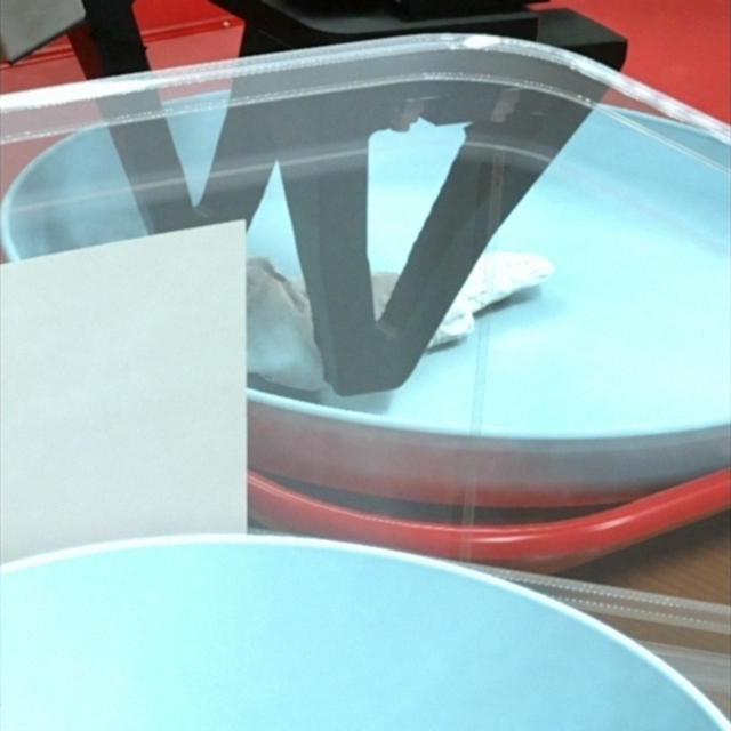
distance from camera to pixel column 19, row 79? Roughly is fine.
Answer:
That's 0.71m.
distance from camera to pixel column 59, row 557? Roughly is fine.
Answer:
The depth is 0.37m.
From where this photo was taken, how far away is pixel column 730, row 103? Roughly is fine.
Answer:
Pixel column 730, row 103 sits about 0.73m away.
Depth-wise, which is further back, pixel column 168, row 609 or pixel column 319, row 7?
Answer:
Probably pixel column 319, row 7.
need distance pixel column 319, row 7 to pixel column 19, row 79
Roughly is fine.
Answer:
Around 0.25m, point to point.
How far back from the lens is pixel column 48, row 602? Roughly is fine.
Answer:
Pixel column 48, row 602 sits about 0.37m away.
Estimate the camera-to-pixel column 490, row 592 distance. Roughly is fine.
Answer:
The depth is 0.37m.
